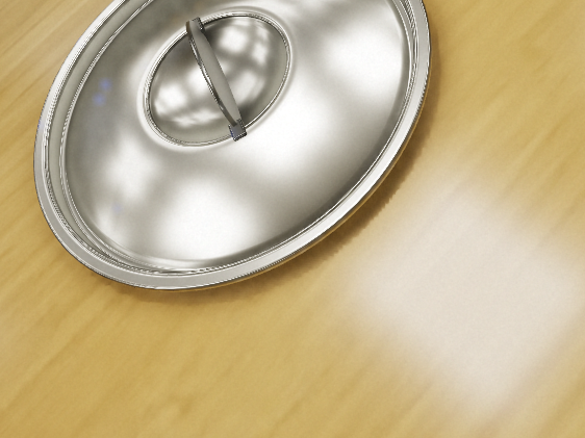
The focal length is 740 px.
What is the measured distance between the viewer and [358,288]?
0.175 m

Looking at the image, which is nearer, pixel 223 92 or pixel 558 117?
pixel 558 117

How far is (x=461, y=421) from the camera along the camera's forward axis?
0.154 meters

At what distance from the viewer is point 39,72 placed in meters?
0.255

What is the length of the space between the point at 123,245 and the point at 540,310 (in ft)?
0.362

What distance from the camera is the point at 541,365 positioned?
0.151 metres

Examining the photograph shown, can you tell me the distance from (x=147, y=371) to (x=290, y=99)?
76 mm

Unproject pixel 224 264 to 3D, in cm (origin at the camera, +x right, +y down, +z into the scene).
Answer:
(-1.6, 1.1, 18.6)

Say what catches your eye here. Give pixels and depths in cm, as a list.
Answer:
- silver pot lid [324, 49]: 19.9 cm

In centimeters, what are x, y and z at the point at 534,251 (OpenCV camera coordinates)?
(5.4, 0.7, 16.1)

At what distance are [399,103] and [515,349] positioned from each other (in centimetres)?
7.0

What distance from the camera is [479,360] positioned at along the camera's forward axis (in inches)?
6.18

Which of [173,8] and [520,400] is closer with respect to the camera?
[520,400]

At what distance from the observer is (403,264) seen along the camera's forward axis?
0.568ft

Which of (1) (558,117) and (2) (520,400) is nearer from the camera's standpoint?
(2) (520,400)

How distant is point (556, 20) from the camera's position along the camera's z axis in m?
0.183

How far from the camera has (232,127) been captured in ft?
0.649
